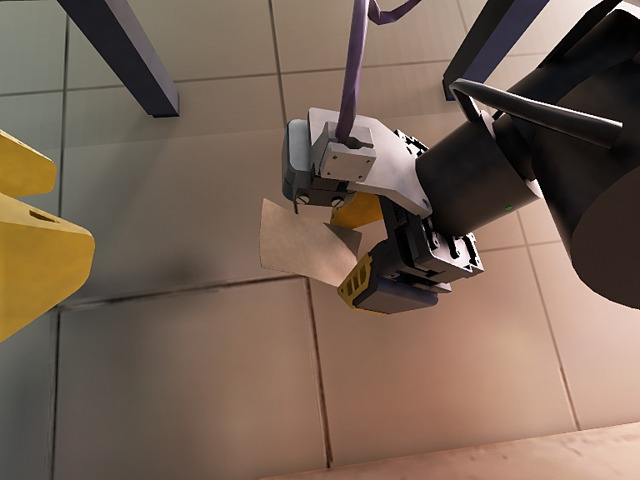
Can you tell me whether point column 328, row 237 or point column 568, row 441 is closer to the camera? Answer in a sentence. That would be point column 328, row 237.
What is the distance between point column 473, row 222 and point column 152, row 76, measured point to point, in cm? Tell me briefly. About 41.2 centimetres apart.
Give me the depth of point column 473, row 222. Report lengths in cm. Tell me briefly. Maybe 16.8 centimetres.
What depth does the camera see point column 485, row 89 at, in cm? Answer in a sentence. That's 10.1 centimetres.
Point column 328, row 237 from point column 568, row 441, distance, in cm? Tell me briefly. Just about 39.2 centimetres.
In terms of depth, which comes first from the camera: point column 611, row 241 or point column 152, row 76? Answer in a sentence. Point column 611, row 241 is the nearer one.
